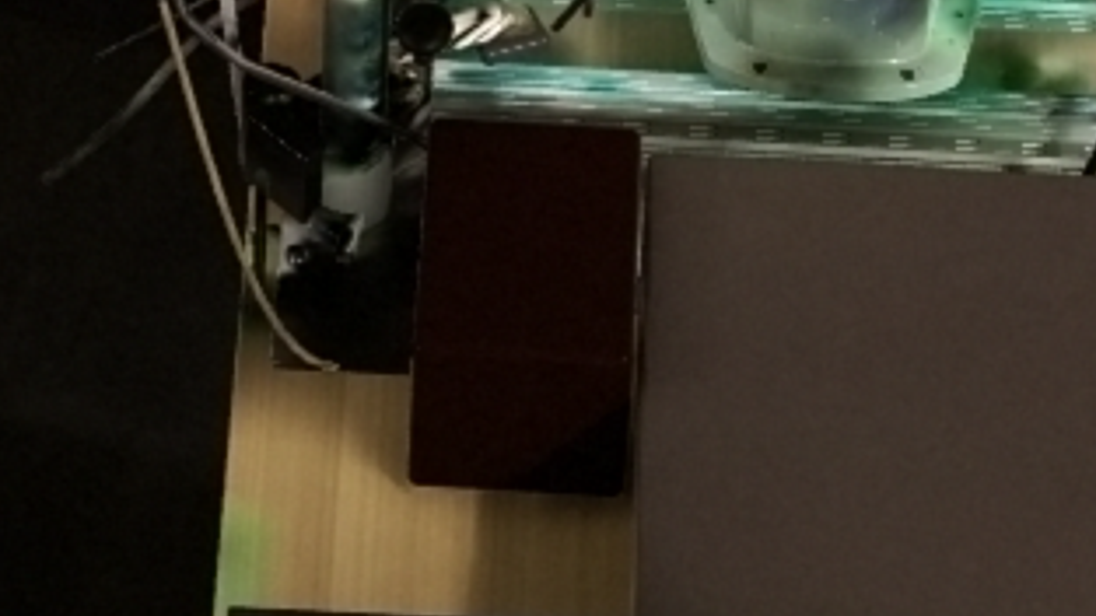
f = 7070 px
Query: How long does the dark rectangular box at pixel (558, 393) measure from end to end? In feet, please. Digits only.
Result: 0.6
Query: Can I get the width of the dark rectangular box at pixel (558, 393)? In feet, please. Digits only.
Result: 0.4
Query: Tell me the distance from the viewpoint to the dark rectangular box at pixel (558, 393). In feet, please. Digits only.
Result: 11.6
